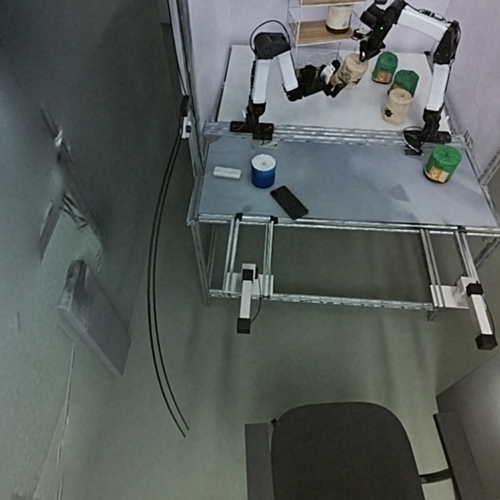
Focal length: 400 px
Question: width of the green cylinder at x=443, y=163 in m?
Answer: It measures about 0.12 m.

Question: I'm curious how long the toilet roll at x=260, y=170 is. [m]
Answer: Best guess, 0.14 m.

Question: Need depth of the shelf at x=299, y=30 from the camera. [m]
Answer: About 1.91 m from the camera.

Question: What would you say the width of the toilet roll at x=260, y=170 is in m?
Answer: Around 0.10 m, I'd say.

